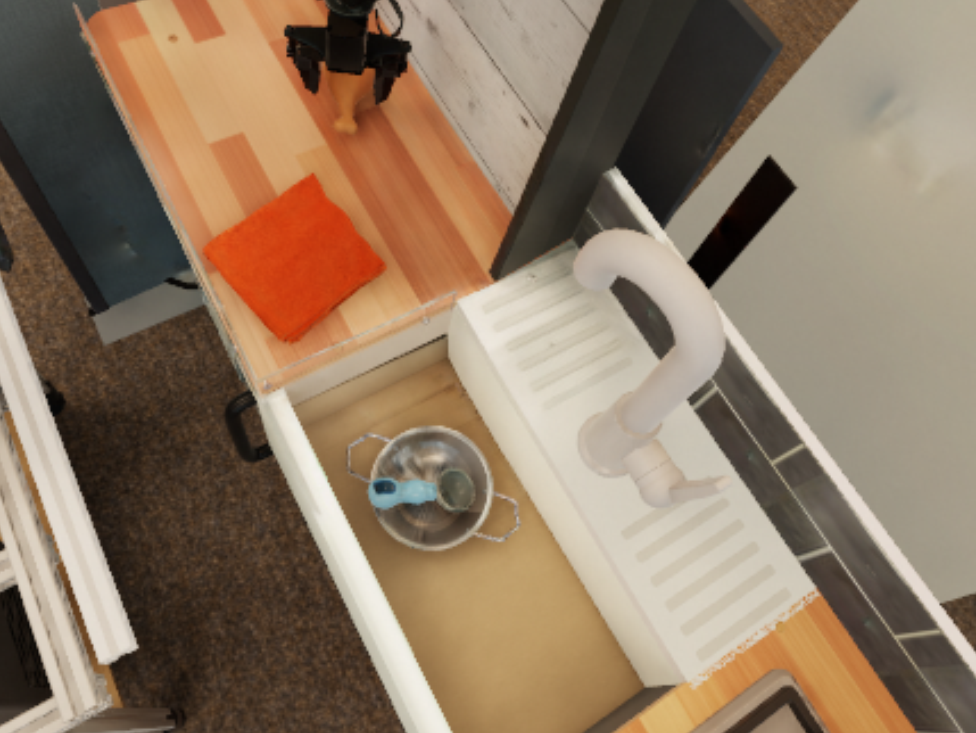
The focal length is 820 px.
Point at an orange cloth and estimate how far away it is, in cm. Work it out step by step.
Location: (274, 262)
Edges: (242, 300), (347, 215)
Size in the image = √((347 − 242)² + (300 − 215)²) = 135 px
Real size ≈ 10.8 cm
Depth = focal length × real size / size in the image = 820 × 10.8 / 135 = 65.6 cm
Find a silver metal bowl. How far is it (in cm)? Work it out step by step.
Location: (422, 533)
Edges: (424, 425), (440, 550)
Size in the image = √((440 − 424)² + (550 − 425)²) = 126 px
Real size ≈ 9.9 cm
Depth = focal length × real size / size in the image = 820 × 9.9 / 126 = 64.4 cm
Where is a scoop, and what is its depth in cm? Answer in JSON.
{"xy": [451, 483], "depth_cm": 67.6}
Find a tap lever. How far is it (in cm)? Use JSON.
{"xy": [663, 488], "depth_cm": 54.6}
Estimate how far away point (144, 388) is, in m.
1.113
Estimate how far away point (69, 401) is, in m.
1.089
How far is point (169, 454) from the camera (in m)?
1.077
